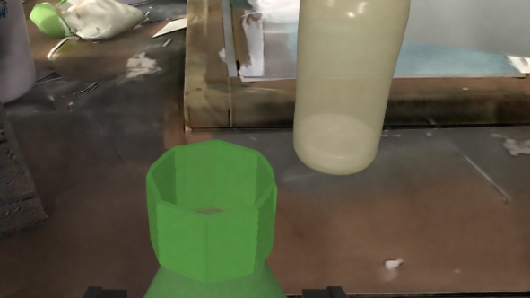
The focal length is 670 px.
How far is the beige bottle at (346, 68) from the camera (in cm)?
53.3
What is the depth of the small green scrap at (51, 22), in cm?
78.2
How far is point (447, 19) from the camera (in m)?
0.855
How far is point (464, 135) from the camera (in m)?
0.650
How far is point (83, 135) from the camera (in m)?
0.659
